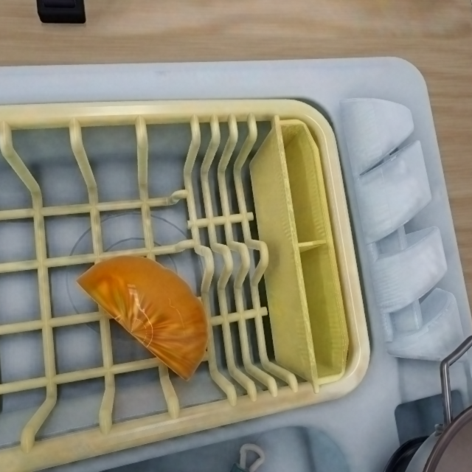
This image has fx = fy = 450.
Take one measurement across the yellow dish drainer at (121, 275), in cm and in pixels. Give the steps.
Physical size: about 13.2 cm
Edge pixels: (116, 101), (126, 448)
Size in the image = sqrt((126 - 116)^2 + (448 - 101)^2) = 347 px
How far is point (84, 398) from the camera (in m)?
0.206
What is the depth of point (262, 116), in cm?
19.9
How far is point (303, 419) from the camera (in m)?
0.185
